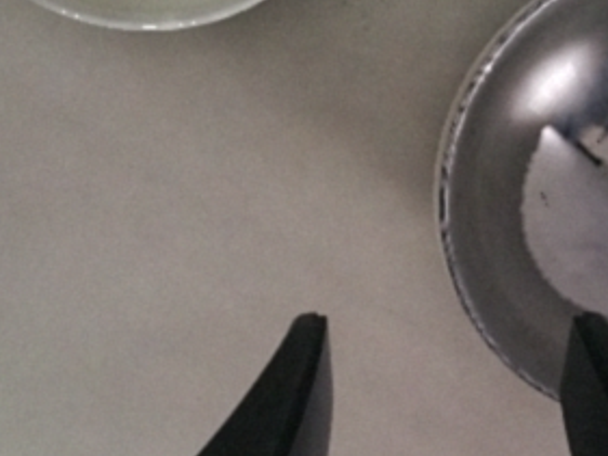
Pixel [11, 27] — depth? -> ~233 mm
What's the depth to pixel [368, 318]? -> ~242 mm
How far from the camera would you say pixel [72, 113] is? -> ~238 mm
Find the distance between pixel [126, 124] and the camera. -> ~236 mm
